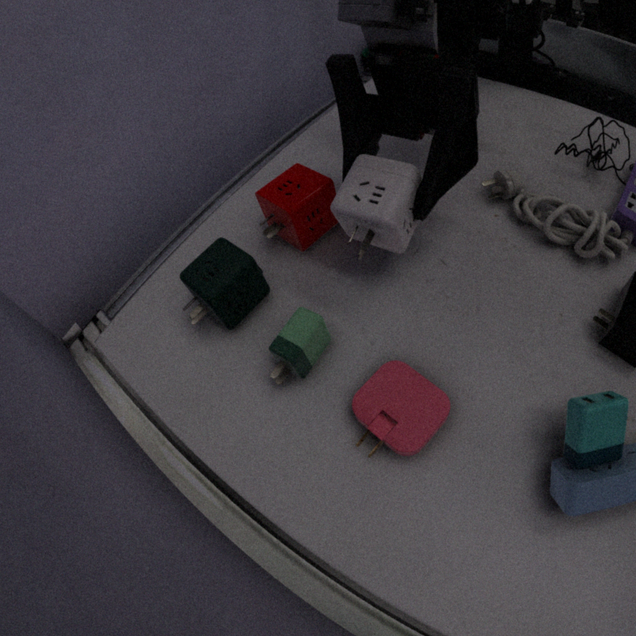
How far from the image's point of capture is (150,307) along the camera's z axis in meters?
0.407

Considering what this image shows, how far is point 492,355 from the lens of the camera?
0.293 m

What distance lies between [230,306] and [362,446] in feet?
0.546

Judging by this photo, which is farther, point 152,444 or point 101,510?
point 152,444

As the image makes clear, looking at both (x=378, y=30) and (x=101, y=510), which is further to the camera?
(x=378, y=30)

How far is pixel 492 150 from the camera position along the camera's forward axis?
423 millimetres

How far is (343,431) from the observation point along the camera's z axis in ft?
0.953

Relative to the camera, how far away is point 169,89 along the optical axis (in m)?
0.407

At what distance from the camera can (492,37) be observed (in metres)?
0.281

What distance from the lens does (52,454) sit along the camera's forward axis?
0.173 meters

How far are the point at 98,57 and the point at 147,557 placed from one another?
47.0 centimetres

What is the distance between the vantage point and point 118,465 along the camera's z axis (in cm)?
24.5

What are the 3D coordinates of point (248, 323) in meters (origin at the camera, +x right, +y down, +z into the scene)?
(-0.067, 0.005, 0.364)

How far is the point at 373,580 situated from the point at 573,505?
0.146 meters

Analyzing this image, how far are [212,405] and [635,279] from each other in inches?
15.67

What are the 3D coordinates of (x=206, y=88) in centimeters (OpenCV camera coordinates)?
(-15.8, -31.7, 44.9)

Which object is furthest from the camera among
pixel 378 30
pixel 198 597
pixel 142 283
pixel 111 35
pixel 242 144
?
pixel 242 144
